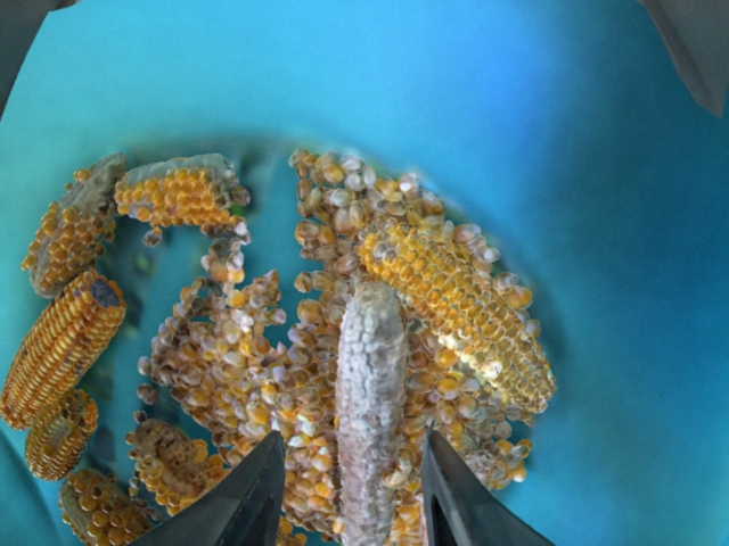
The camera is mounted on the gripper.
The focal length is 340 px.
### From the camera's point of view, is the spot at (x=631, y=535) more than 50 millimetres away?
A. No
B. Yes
B.

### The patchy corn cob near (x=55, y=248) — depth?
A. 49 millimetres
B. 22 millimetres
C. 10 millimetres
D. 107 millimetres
D.

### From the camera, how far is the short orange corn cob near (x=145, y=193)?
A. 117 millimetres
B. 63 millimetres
A.

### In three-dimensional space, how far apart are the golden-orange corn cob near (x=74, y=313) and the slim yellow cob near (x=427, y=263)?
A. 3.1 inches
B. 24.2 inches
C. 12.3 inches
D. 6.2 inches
D.

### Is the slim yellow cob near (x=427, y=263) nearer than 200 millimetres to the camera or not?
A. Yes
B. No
A.

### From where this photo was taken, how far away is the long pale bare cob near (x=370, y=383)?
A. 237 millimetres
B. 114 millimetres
B.

